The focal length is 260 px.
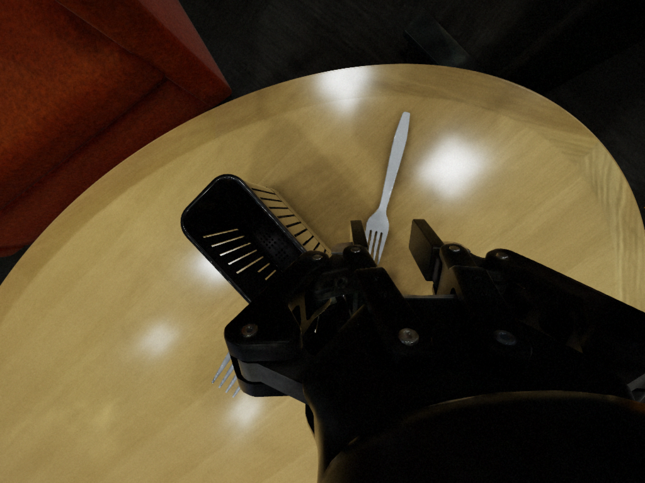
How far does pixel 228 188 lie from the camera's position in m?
0.218

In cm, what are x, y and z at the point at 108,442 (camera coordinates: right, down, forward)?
(-31.7, 29.8, 38.6)

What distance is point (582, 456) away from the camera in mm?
30

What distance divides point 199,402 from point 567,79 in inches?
31.16

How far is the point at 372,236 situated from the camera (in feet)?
0.947

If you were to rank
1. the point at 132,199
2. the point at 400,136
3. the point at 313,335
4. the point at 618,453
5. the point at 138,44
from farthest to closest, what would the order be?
the point at 138,44 → the point at 132,199 → the point at 400,136 → the point at 313,335 → the point at 618,453

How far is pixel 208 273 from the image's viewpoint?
32.6 centimetres

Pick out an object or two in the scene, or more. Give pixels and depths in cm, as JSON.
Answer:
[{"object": "black container", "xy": [216, 216], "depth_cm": 24.7}]

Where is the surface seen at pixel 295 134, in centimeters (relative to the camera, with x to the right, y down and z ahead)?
(-3.0, -11.8, 28.9)

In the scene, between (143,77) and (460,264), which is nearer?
(460,264)

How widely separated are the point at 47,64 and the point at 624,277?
84.1 centimetres

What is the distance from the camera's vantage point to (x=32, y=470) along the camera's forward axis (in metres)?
0.411

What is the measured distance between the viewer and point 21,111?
1.436 ft

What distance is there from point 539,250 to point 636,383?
25.3 centimetres

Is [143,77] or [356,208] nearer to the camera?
[356,208]

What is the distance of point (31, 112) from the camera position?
43.7 centimetres

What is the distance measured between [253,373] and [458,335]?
65mm

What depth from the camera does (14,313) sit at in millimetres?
367
